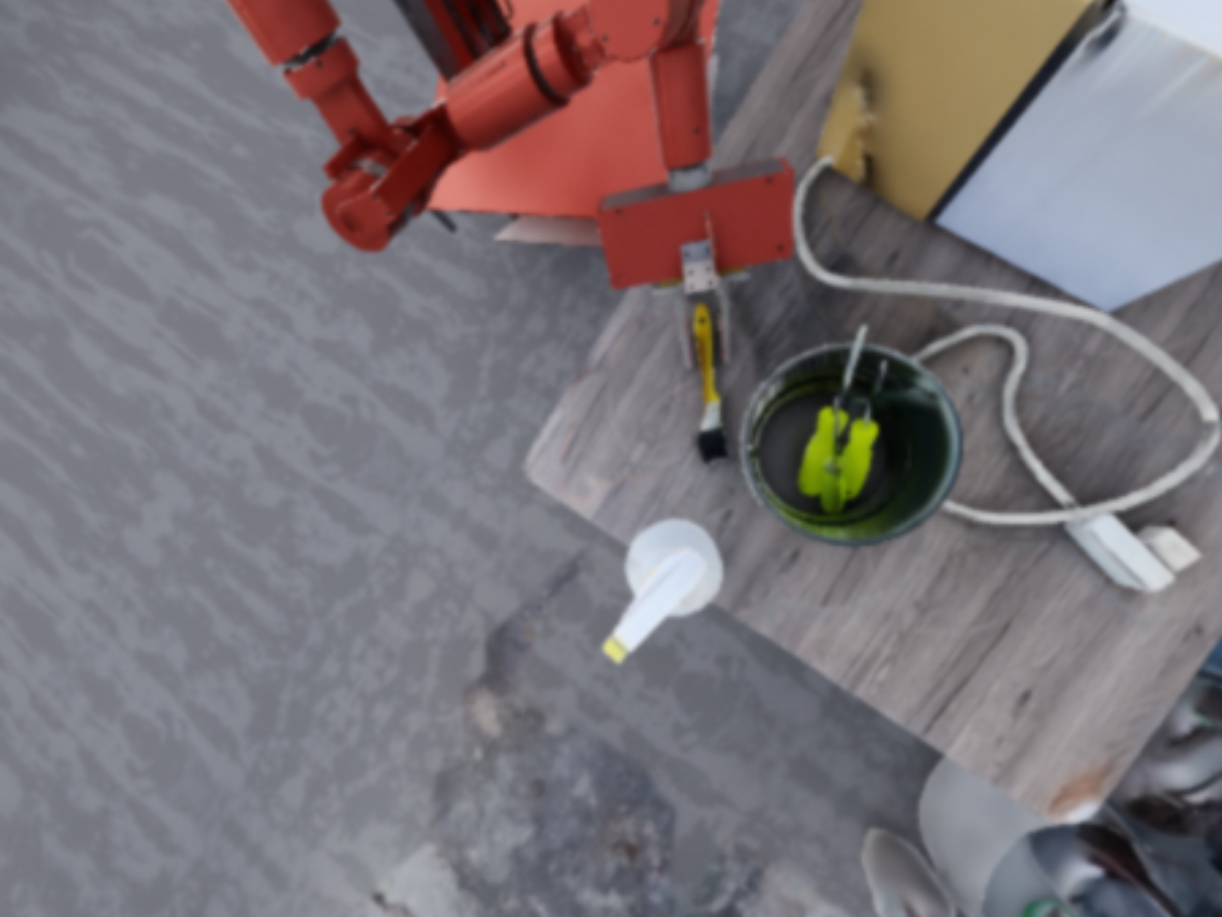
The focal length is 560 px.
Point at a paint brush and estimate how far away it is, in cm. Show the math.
Pixel: (713, 427)
Edge pixels: (695, 326), (714, 460)
Apparent span = sqrt((714 - 695)^2 + (460 - 326)^2) = 135 px
Physical span ≈ 14.8 cm
Depth = focal length * physical span / apparent span = 560 * 14.8 / 135 = 61.4 cm
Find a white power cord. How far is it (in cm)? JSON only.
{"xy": [1209, 438], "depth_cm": 47.2}
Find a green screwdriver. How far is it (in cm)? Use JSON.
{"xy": [816, 459], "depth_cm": 52.0}
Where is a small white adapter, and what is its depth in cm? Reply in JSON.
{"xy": [1174, 552], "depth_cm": 47.8}
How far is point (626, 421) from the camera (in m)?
0.631
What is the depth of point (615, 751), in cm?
127.2
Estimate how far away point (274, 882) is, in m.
1.453
